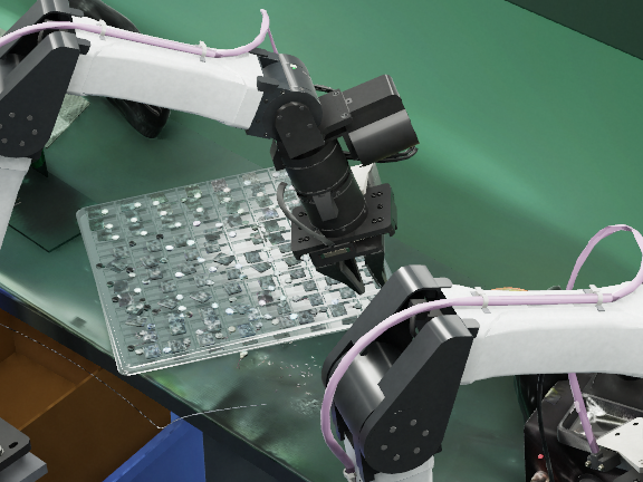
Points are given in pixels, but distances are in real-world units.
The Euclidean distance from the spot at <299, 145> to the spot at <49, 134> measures 0.23 m.
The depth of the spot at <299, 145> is 2.17 m.
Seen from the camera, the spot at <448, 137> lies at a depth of 2.68 m.
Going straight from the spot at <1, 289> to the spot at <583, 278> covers 0.62 m.
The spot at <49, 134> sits 2.10 m from the camera.
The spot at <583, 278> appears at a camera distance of 2.46 m.
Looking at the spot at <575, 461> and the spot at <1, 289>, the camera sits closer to the spot at <575, 461>.
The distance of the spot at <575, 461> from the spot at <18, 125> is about 0.58 m.
